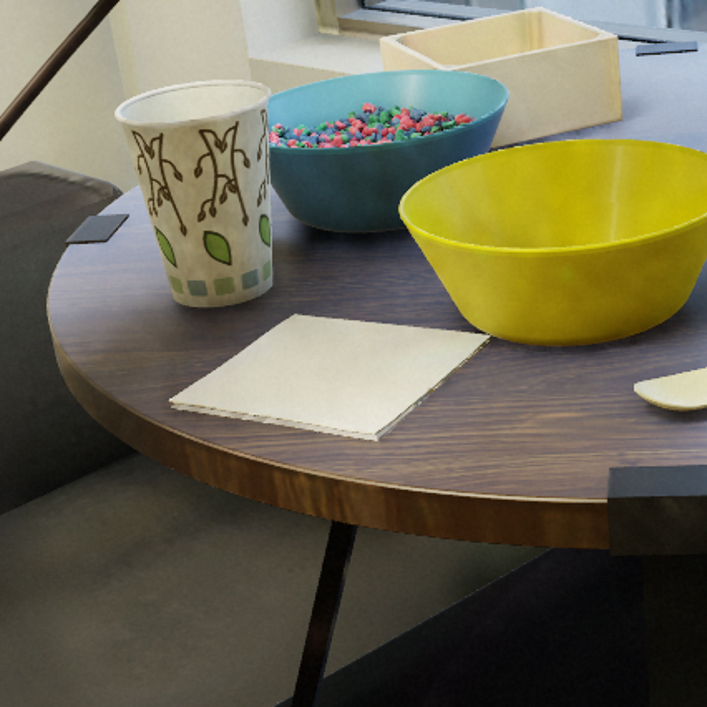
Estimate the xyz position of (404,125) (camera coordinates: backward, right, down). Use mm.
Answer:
(-1148, 33, -151)

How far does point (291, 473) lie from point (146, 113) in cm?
29.6

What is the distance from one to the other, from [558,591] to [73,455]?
947 mm

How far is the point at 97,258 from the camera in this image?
109.8 centimetres

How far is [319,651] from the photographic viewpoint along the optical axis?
1219mm

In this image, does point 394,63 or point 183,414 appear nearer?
point 183,414

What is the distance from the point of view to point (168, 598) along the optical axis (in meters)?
1.93

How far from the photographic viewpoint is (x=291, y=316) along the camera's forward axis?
0.97 metres

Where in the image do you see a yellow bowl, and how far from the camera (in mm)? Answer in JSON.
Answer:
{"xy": [608, 253], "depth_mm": 827}

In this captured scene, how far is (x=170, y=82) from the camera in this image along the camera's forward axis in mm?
2641

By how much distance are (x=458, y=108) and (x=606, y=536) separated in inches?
18.73

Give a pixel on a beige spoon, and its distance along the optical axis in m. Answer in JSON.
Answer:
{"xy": [681, 397], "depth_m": 0.810}

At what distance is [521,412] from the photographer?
0.82 m

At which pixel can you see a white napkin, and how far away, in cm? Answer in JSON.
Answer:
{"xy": [334, 385], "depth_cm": 86.4}

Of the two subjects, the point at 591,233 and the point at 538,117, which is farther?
the point at 538,117

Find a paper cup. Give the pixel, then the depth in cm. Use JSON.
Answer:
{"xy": [219, 199], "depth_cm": 95.9}

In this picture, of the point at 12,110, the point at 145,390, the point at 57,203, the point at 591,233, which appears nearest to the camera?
the point at 12,110

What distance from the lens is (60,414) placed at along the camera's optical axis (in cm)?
220.9

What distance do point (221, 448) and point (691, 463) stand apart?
0.22 m

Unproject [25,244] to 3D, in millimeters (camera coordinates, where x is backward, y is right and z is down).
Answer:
(-2162, -408, -135)

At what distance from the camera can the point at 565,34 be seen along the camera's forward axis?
1.28m
